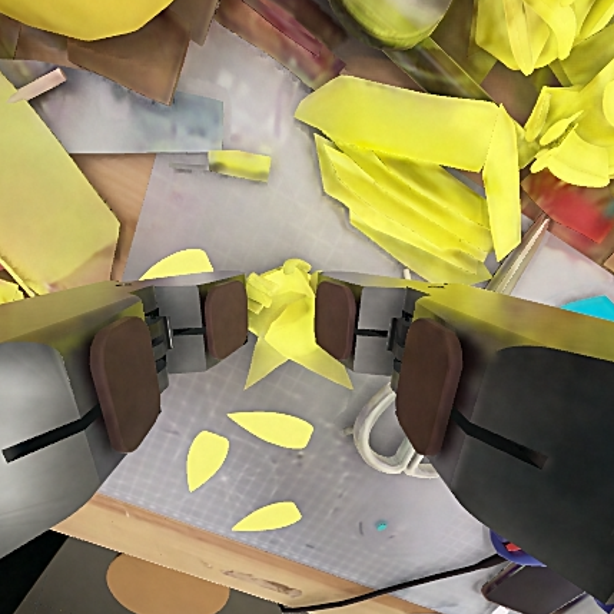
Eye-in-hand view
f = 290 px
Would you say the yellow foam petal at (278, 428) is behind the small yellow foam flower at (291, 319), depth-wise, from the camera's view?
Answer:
yes
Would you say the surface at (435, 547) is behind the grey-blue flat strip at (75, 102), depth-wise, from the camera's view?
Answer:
yes
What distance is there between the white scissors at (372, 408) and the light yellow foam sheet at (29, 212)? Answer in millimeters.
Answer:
about 210 millimeters
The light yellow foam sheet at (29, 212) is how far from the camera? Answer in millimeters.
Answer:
about 144 millimeters
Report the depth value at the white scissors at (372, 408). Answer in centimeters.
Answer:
about 17.2 centimeters
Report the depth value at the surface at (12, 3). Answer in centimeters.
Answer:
about 12.7 centimeters
